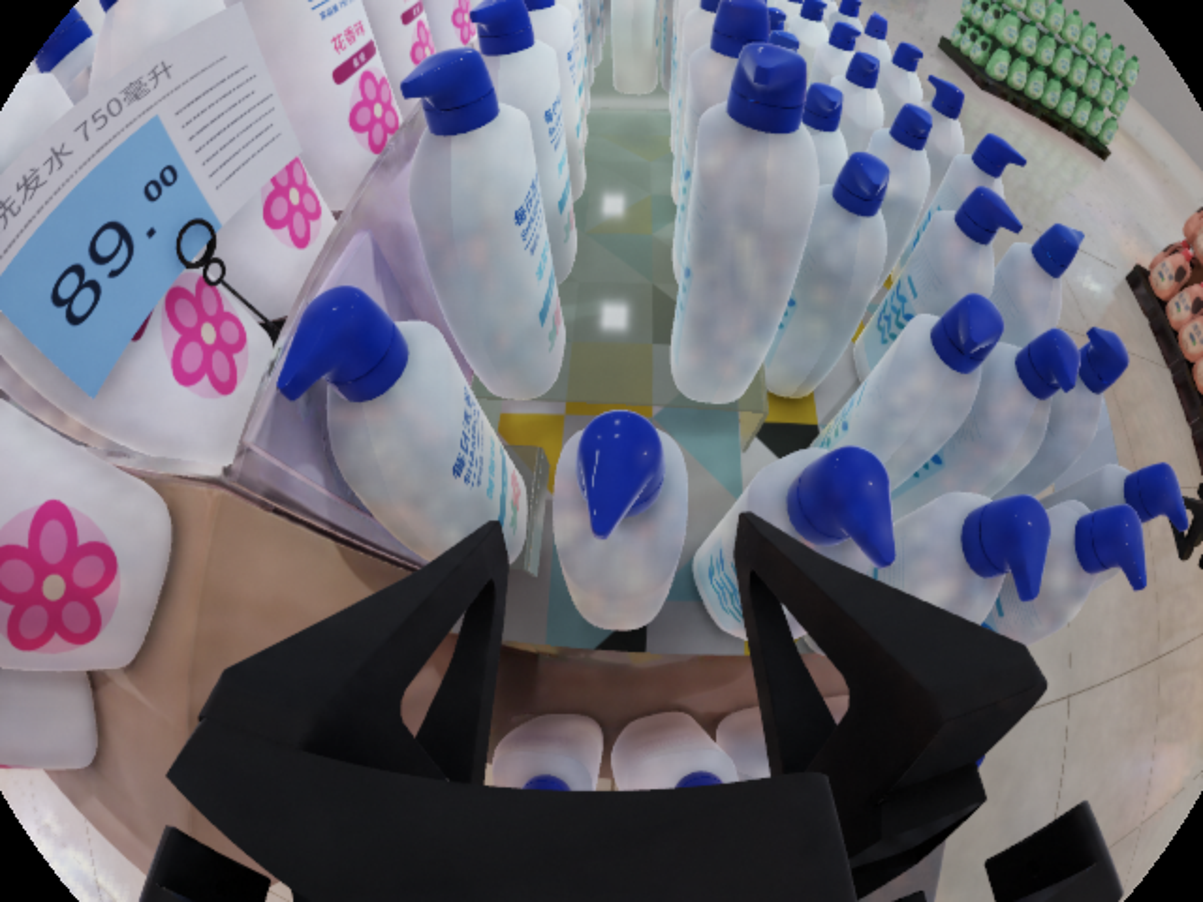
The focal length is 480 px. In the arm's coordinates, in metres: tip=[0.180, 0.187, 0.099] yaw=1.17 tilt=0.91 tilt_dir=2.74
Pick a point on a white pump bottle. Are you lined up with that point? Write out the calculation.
White pump bottle: at (750, 215)
Going straight down, the gripper lands at: (621, 585)
Gap right in the image: about 0.066 m
Gap up in the image: about 0.149 m
Image right, in the arm's axes = (cos(yaw), sin(yaw)) = (cos(1.17), sin(1.17)) = (0.390, 0.921)
Image up, in the arm's axes = (-sin(yaw), cos(yaw)) = (-0.921, 0.390)
Move = gap right * image right + gap up * image up = 0.066 * (0.390, 0.921) + 0.149 * (-0.921, 0.390) = (-0.111, 0.119) m
Goal = tip + move = (0.180, 0.187) + (-0.111, 0.119) = (0.069, 0.306) m
Length of the move = sqrt((-0.111)^2 + 0.119^2) = 0.163 m
Lined up (within 0.02 m)? 0.163 >= 0.02, so no
